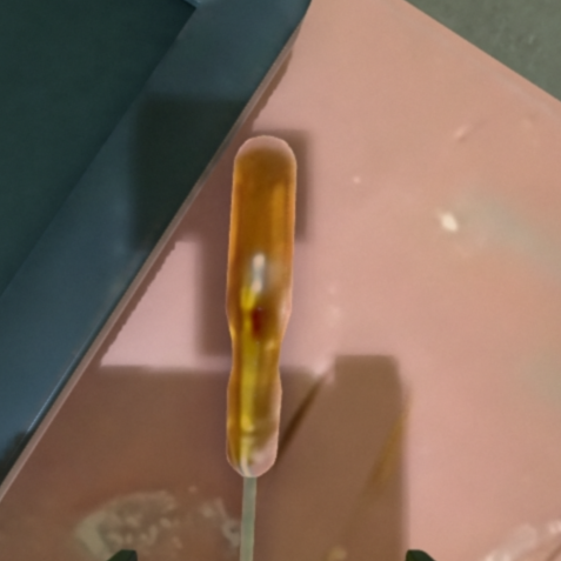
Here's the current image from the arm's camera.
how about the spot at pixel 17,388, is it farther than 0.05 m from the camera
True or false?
True
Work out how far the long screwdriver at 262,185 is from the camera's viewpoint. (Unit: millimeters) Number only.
166
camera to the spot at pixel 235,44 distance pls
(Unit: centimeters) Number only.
13.7
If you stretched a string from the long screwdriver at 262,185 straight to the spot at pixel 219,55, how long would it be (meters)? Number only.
0.040
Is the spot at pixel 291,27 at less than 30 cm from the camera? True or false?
True
